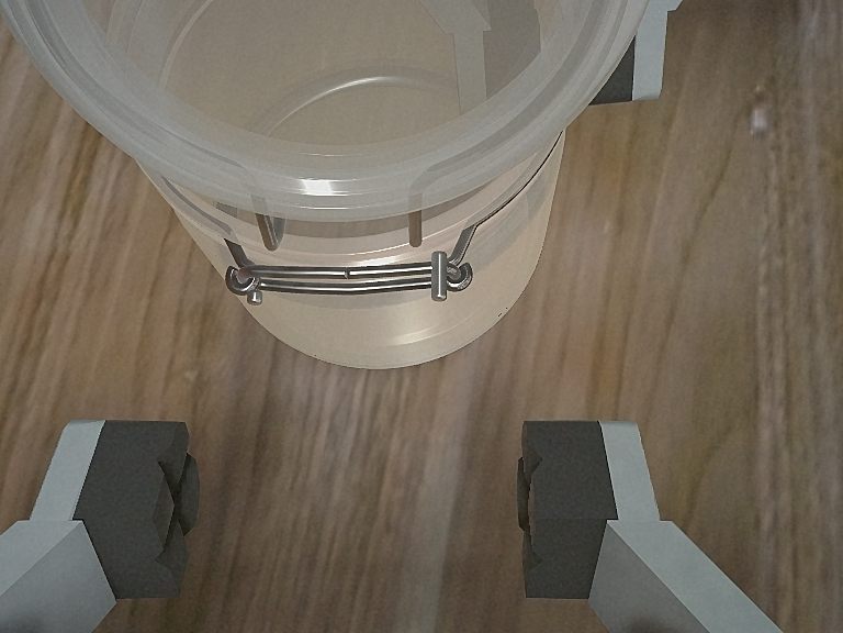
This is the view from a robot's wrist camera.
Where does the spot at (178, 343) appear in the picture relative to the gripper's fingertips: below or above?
above
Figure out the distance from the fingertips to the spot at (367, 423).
12.9 centimetres
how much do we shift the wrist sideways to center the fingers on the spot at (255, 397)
left 3.8 centimetres
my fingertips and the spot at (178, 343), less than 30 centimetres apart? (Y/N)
Y
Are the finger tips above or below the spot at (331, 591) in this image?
above
